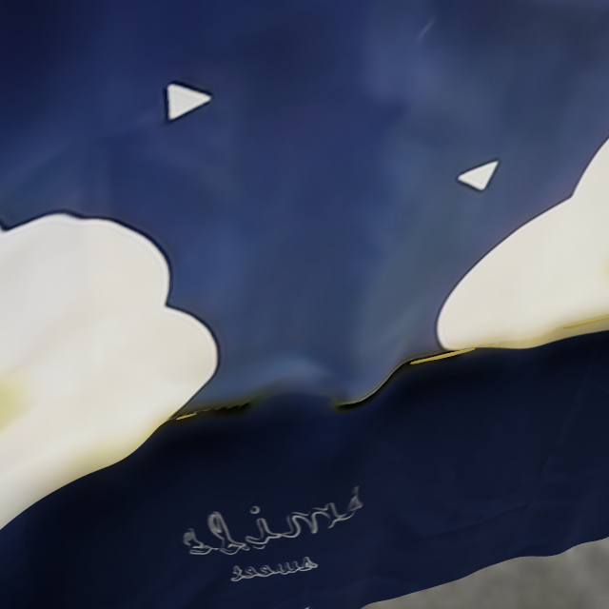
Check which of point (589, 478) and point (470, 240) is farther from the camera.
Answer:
point (589, 478)
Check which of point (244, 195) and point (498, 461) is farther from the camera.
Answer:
point (498, 461)
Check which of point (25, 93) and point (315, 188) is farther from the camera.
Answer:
point (315, 188)
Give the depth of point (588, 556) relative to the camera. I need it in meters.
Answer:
around 1.726m
